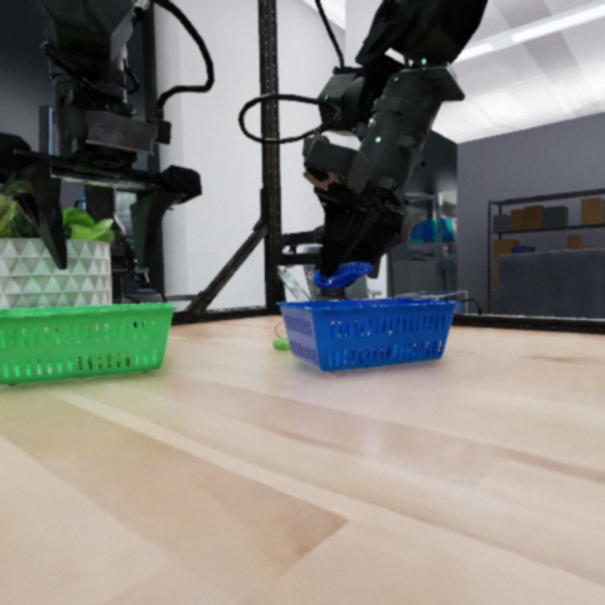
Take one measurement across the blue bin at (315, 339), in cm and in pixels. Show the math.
Real span ≈ 15.6 cm
Edge pixels: (287, 338), (448, 332)
Apparent span = sqrt((448 - 287)^2 + (338 - 332)^2) = 161 px
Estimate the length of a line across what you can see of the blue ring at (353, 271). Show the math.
Real span ≈ 5.7 cm
Edge pixels: (313, 282), (371, 267)
Apparent span = sqrt((371 - 313)^2 + (282 - 267)^2) = 60 px
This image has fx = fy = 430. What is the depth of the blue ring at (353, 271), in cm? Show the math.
Depth = focal length * real span / apparent span = 430 * 5.7 / 60 = 40.9 cm
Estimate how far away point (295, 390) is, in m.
0.33
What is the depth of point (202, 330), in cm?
71.9
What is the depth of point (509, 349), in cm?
49.3
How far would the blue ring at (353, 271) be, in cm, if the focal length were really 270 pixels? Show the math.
Depth = focal length * real span / apparent span = 270 * 5.7 / 60 = 25.6 cm
